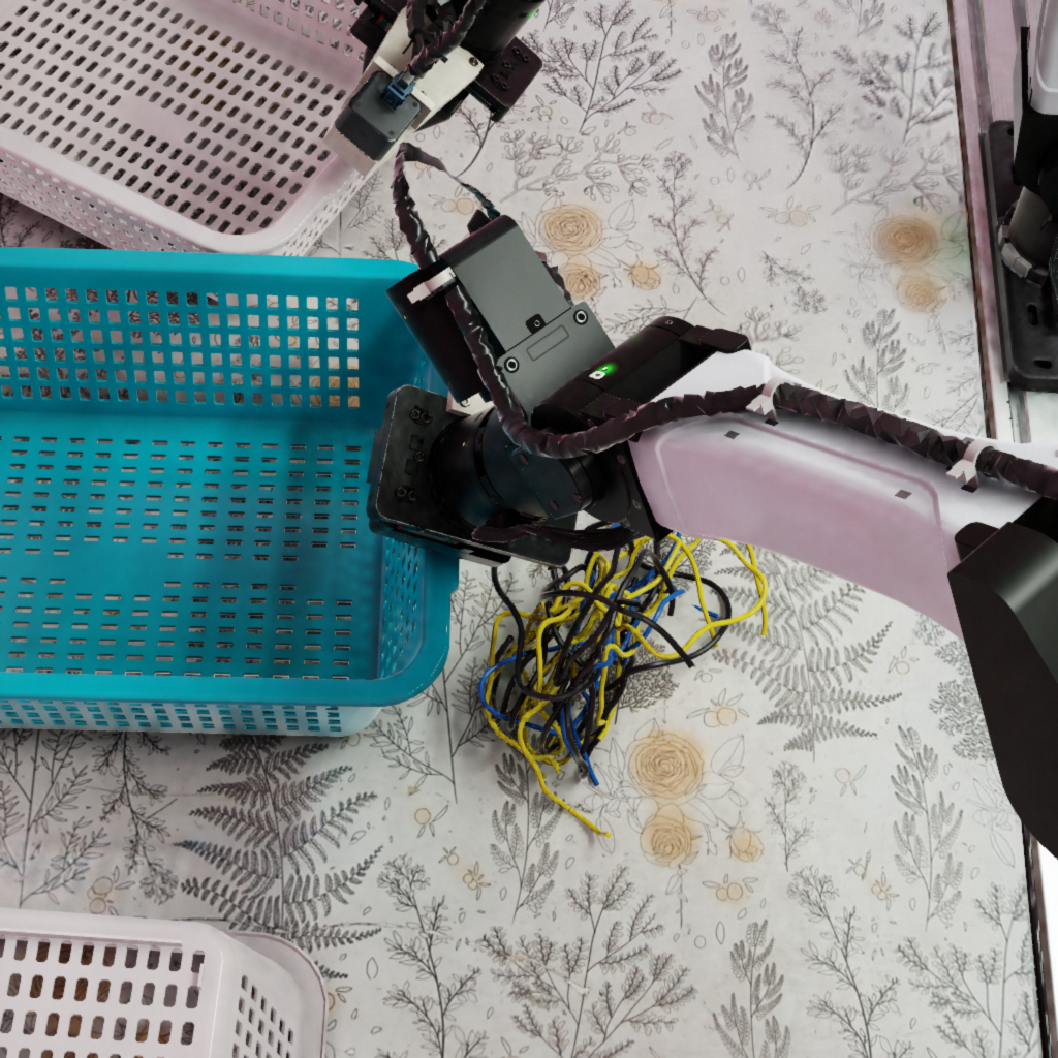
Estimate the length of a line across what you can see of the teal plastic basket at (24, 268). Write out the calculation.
Actual size ≈ 25.0 cm
Edges: (229, 254), (229, 733)
Apparent size = 733 - 254 = 479 px
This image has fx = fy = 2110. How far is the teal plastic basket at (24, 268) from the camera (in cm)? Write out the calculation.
Distance from the camera = focal length · actual size / apparent size = 2110 · 25.0 / 479 = 110.1 cm
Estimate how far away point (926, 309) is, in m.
1.249
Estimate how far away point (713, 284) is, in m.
1.251
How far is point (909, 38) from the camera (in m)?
1.372
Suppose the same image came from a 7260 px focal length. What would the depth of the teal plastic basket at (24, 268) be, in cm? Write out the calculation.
Distance from the camera = focal length · actual size / apparent size = 7260 · 25.0 / 479 = 378.9 cm
